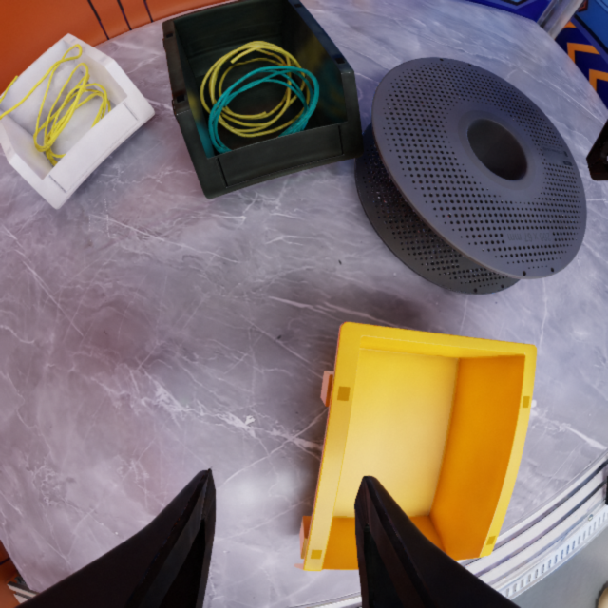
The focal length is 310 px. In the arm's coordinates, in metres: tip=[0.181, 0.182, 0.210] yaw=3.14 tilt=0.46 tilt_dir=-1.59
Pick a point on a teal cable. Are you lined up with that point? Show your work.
Teal cable: pixel (221, 101)
Going straight down, the gripper lands at: (290, 410)
Error right in the picture: about -0.068 m
Error up in the picture: about 0.241 m
Picture right, in the arm's axes = (cos(yaw), sin(yaw)) = (cos(3.14), sin(3.14)) = (-1.000, 0.002)
Picture up, in the arm's axes = (-sin(yaw), cos(yaw)) = (-0.002, -1.000)
Move = error right * picture right + error up * picture up = -0.068 * (-1.000, 0.002) + 0.241 * (-0.002, -1.000) = (0.068, -0.241) m
Target = tip + move = (0.181, 0.182) + (0.068, -0.241) = (0.249, -0.059) m
Distance to move = sqrt(0.068^2 + (-0.241)^2) = 0.250 m
Lined up (within 0.02 m)? 0.250 >= 0.02, so no
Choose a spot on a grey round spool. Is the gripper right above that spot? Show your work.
Grey round spool: pixel (458, 156)
Going straight down, the gripper lands at: (290, 410)
Error right in the picture: about 0.104 m
Error up in the picture: about 0.171 m
Picture right, in the arm's axes = (cos(yaw), sin(yaw)) = (cos(3.14), sin(3.14)) = (-1.000, 0.002)
Picture up, in the arm's axes = (-sin(yaw), cos(yaw)) = (-0.002, -1.000)
Move = error right * picture right + error up * picture up = 0.104 * (-1.000, 0.002) + 0.171 * (-0.002, -1.000) = (-0.104, -0.171) m
Target = tip + move = (0.181, 0.182) + (-0.104, -0.171) = (0.077, 0.011) m
Distance to move = sqrt((-0.104)^2 + (-0.171)^2) = 0.200 m
Lined up (within 0.02 m)? 0.200 >= 0.02, so no
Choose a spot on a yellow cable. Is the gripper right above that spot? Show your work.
Yellow cable: pixel (262, 44)
Going straight down, the gripper lands at: (290, 410)
Error right in the picture: about -0.037 m
Error up in the picture: about 0.291 m
Picture right, in the arm's axes = (cos(yaw), sin(yaw)) = (cos(3.14), sin(3.14)) = (-1.000, 0.002)
Picture up, in the arm's axes = (-sin(yaw), cos(yaw)) = (-0.002, -1.000)
Move = error right * picture right + error up * picture up = -0.037 * (-1.000, 0.002) + 0.291 * (-0.002, -1.000) = (0.036, -0.291) m
Target = tip + move = (0.181, 0.182) + (0.036, -0.291) = (0.217, -0.109) m
Distance to move = sqrt(0.036^2 + (-0.291)^2) = 0.293 m
Lined up (within 0.02 m)? 0.293 >= 0.02, so no
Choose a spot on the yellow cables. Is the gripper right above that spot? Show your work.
Yellow cables: pixel (57, 132)
Going straight down, the gripper lands at: (290, 410)
Error right in the picture: about -0.231 m
Error up in the picture: about 0.225 m
Picture right, in the arm's axes = (cos(yaw), sin(yaw)) = (cos(3.14), sin(3.14)) = (-1.000, 0.002)
Picture up, in the arm's axes = (-sin(yaw), cos(yaw)) = (-0.002, -1.000)
Move = error right * picture right + error up * picture up = -0.231 * (-1.000, 0.002) + 0.225 * (-0.002, -1.000) = (0.231, -0.225) m
Target = tip + move = (0.181, 0.182) + (0.231, -0.225) = (0.412, -0.043) m
Distance to move = sqrt(0.231^2 + (-0.225)^2) = 0.322 m
Lined up (within 0.02 m)? 0.322 >= 0.02, so no
